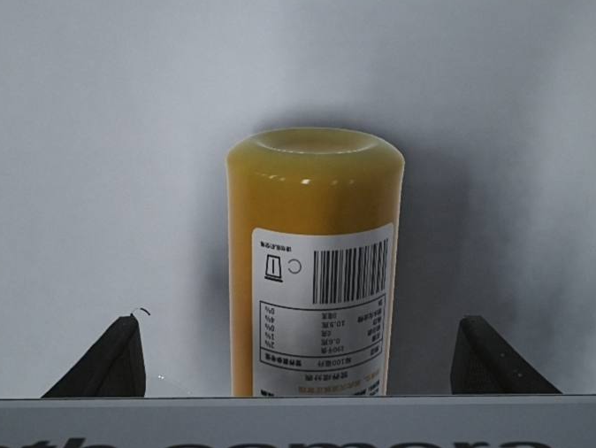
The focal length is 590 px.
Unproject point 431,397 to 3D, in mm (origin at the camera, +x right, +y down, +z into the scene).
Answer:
(6, 8, 26)

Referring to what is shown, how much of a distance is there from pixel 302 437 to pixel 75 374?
0.115 metres

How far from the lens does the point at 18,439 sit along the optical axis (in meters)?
0.023

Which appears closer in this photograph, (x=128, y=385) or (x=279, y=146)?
(x=128, y=385)

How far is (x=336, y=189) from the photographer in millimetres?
154

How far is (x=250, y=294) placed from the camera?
172mm

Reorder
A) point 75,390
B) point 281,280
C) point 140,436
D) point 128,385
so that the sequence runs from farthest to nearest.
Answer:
1. point 281,280
2. point 128,385
3. point 75,390
4. point 140,436

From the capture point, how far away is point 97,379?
124mm

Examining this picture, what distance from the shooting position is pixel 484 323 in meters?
0.145

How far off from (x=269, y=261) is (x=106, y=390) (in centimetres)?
5.6

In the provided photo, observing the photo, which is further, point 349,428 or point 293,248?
point 293,248

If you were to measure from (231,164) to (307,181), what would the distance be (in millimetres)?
26

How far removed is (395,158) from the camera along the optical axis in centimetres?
16.7

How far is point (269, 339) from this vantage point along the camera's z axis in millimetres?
172

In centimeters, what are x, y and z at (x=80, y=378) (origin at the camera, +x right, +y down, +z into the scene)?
(-4.6, 3.2, 12.4)

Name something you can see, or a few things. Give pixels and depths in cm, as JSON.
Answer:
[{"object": "orange juice bottle", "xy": [328, 286], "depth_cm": 16.3}]

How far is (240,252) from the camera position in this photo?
0.172 m
